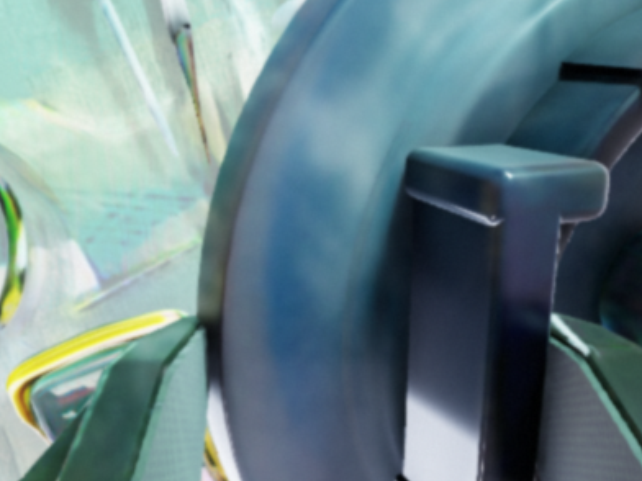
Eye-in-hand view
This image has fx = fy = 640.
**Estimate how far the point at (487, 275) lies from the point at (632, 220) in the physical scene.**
Around 5.9 centimetres, point to point.

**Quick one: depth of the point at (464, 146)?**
Somewhere near 9.9 centimetres.

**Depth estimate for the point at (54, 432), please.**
The depth is 24.9 centimetres.

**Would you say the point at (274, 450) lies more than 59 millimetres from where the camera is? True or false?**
True

